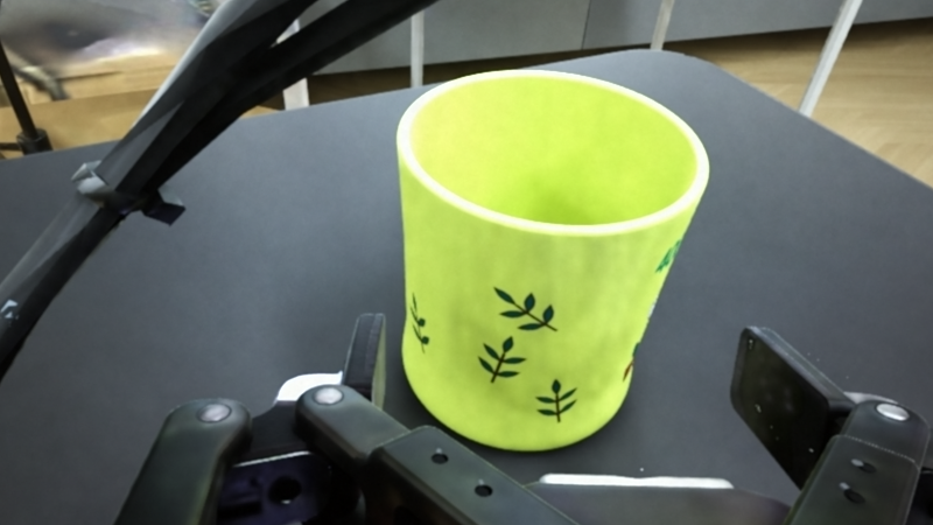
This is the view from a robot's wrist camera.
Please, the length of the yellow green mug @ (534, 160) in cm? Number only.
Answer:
12.2
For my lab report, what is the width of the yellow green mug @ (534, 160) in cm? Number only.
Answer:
7.5
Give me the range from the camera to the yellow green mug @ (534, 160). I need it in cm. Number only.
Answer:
23.6
